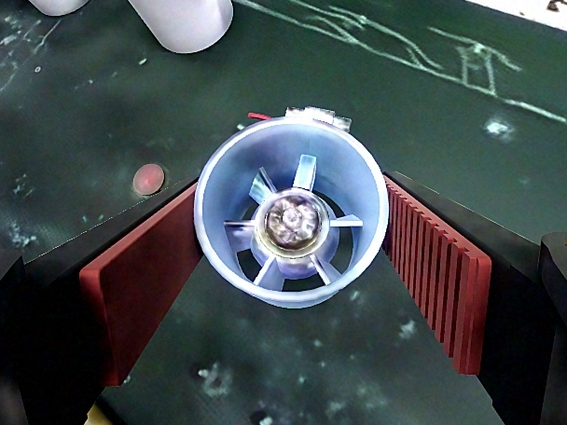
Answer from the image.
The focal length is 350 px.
jaw tips to the small pink disc at pixel column 154, row 177 forward along the gripper's axis (cm):
8.6
lateral move to align with the small pink disc at pixel column 154, row 177 (cm; positive means right):
-8.3
